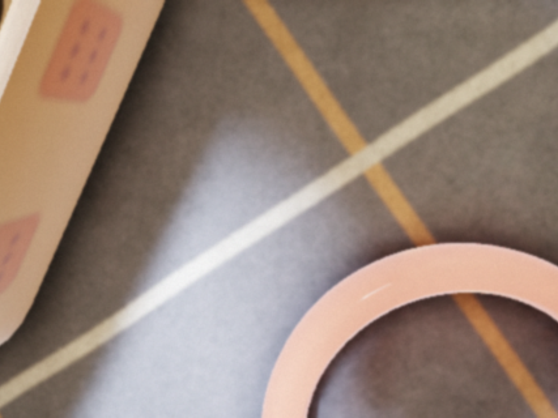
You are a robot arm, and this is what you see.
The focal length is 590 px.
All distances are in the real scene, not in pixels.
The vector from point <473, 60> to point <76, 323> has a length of 9.4cm.
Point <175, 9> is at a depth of 11.2cm.
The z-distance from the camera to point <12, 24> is 6.3cm.
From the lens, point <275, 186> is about 11.6cm away.
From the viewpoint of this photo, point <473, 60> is 11.1cm away.
